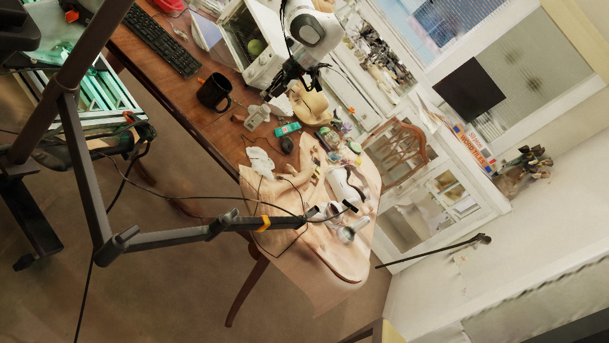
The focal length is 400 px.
nearer the camera? the cupboard door at x=427, y=183 or the black keyboard at x=188, y=65
Tell me briefly.
Answer: the black keyboard
Estimate how far from the lens the bottle at x=261, y=114 is. Tell me briefly.
Answer: Roughly 1.42 m from the viewpoint.
Estimate how far from the lens the surface at x=146, y=111 is. Tell me briefly.
Answer: Maybe 2.32 m.
How much more remote from the camera is the chair at x=421, y=137 than the white controller at x=348, y=233? Tell me briefly.
Answer: The gap is 1.42 m.
How far back from the lens is the white vr headset at x=339, y=183? Tell me briefly.
Answer: Estimated at 1.62 m.
Looking at this photo, what's the depth of the surface at x=110, y=112? Tell me briefly.
Answer: Close to 0.98 m.
The surface at x=179, y=145 and the surface at x=111, y=6: which is further from the camera? Tell me briefly.
Answer: That's the surface at x=179, y=145.
Distance from the white vr headset at x=339, y=183 to the chair at x=421, y=137? Tell me briefly.
Answer: Estimated: 1.46 m.
